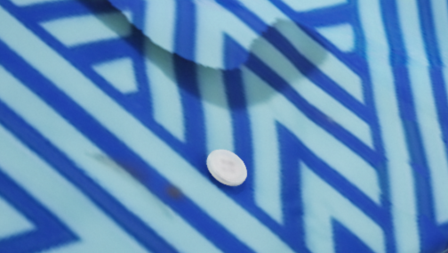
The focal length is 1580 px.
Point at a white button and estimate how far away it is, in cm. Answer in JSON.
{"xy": [226, 169], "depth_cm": 43.2}
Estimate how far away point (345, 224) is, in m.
0.45
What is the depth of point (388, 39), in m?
0.52
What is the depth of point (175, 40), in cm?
45.9
